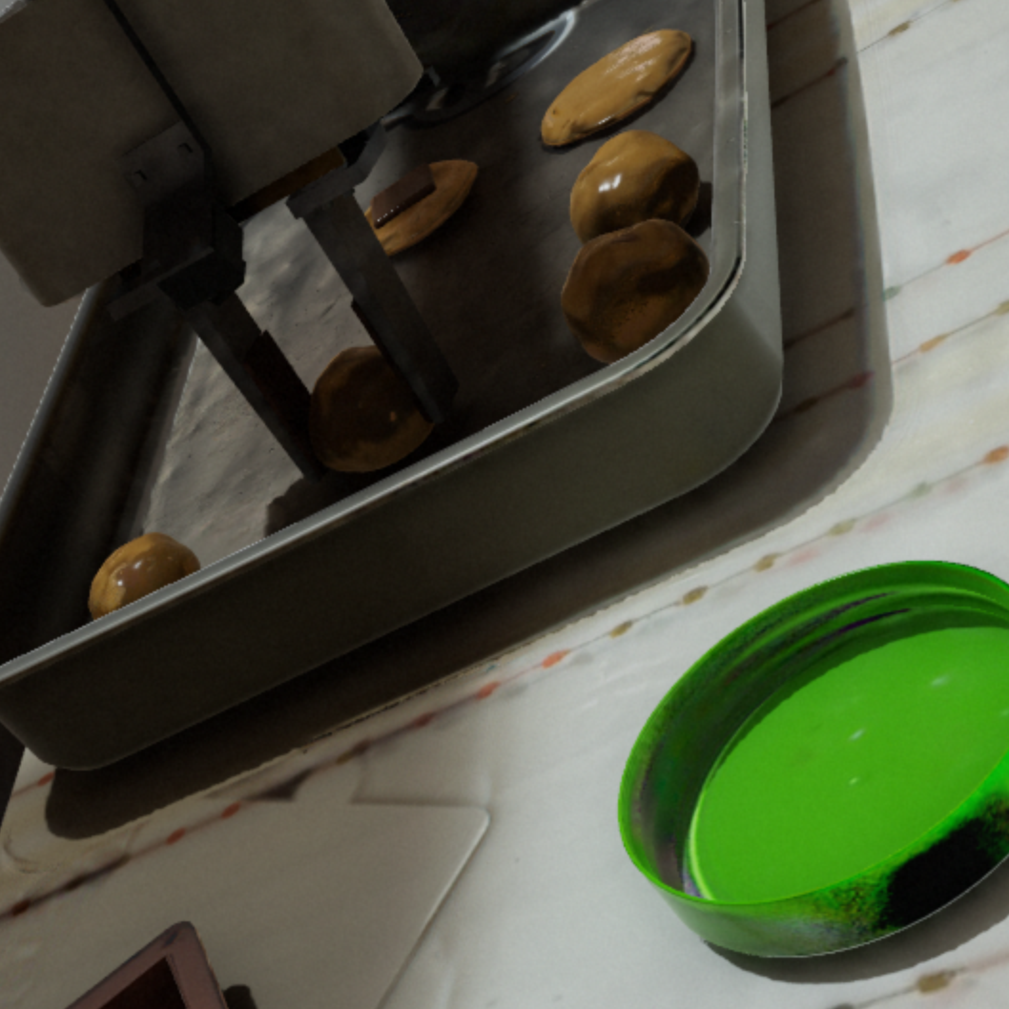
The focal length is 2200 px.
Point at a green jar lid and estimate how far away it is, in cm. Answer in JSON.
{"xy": [798, 735], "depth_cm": 51.2}
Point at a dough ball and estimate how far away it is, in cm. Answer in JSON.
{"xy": [363, 409], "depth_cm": 71.6}
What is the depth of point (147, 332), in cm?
91.5
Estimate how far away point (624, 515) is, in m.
0.615
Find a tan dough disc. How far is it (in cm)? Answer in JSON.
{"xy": [426, 184], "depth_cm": 85.8}
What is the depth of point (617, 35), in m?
0.882
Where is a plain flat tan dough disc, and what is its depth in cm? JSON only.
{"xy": [636, 75], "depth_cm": 81.9}
